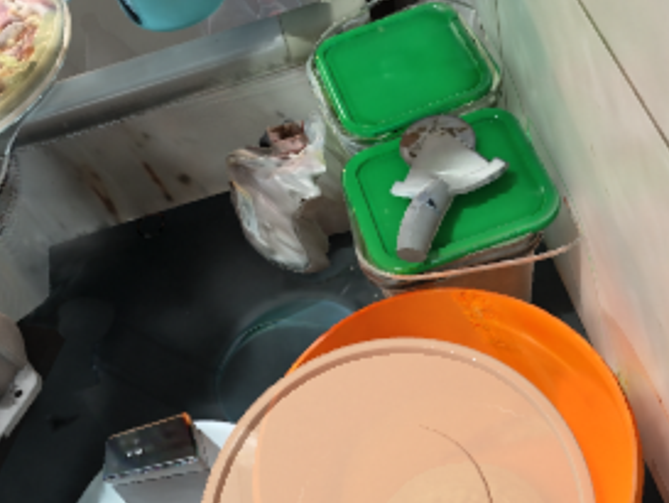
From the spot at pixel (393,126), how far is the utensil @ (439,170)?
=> approx 9.1 cm
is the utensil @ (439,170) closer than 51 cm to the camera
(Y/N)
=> N
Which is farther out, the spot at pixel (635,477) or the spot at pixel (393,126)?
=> The spot at pixel (393,126) sits farther back.
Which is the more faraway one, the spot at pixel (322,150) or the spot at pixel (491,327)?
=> I'd go with the spot at pixel (322,150).
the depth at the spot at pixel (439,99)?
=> Estimated at 101.8 cm.
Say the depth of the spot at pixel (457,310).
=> About 91.9 cm from the camera.
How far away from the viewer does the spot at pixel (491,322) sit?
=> It's about 91.8 cm away.
